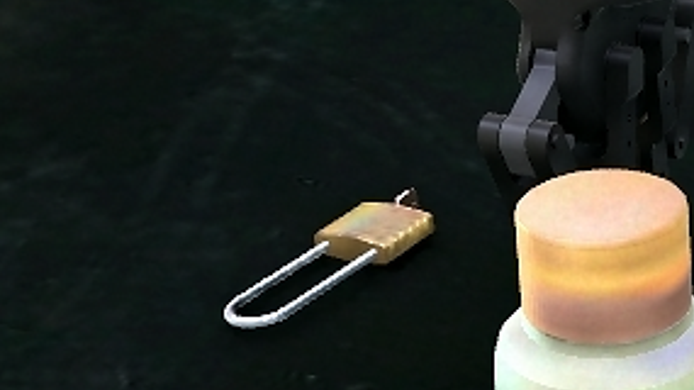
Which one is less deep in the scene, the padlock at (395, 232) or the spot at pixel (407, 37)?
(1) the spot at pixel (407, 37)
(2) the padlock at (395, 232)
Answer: (2) the padlock at (395, 232)
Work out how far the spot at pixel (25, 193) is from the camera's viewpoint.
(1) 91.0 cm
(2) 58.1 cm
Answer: (1) 91.0 cm
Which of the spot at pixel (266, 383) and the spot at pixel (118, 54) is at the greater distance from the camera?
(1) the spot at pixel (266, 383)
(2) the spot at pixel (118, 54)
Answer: (2) the spot at pixel (118, 54)
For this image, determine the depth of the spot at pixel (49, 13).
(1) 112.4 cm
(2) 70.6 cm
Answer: (1) 112.4 cm
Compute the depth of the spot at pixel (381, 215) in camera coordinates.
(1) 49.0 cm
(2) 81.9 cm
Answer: (2) 81.9 cm
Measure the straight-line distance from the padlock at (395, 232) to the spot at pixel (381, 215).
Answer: 1.8 cm
